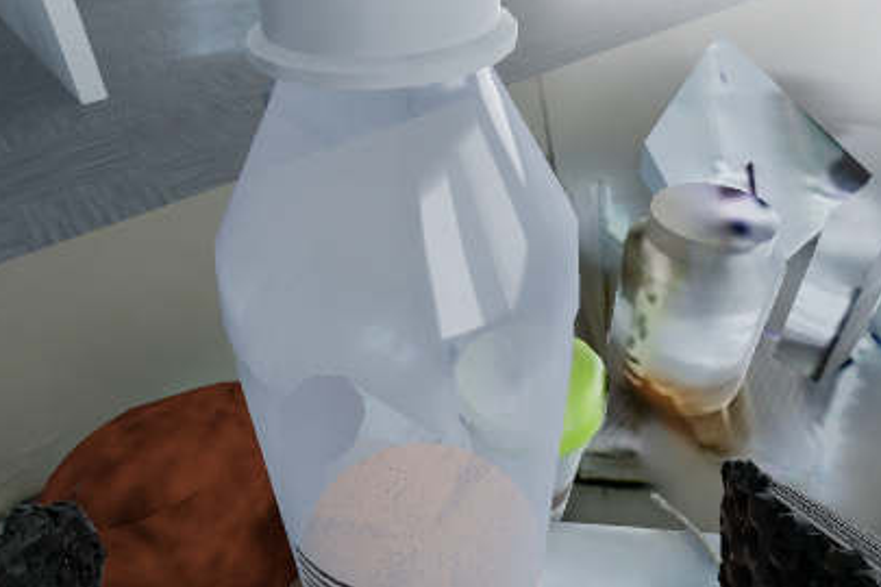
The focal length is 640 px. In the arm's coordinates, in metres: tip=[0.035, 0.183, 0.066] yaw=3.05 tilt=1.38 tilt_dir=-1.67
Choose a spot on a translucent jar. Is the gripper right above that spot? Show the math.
Translucent jar: pixel (673, 327)
Where the gripper would land: below the picture
Error right in the picture ≈ 0.170 m
Error up in the picture ≈ 0.259 m
Picture right, in the arm's axes = (cos(yaw), sin(yaw)) = (cos(3.05), sin(3.05)) = (-0.996, 0.091)
Picture up, in the arm's axes = (-sin(yaw), cos(yaw)) = (-0.091, -0.996)
Move = error right × picture right + error up × picture up = 0.170 × (-0.996, 0.091) + 0.259 × (-0.091, -0.996) = (-0.193, -0.242) m
New position = tip + move = (0.035, 0.183) + (-0.193, -0.242) = (-0.158, -0.059) m
Distance to move = √((-0.193)² + (-0.242)²) = 0.310 m
Lined up (within 0.02 m)? 0.310 ≥ 0.02, so no
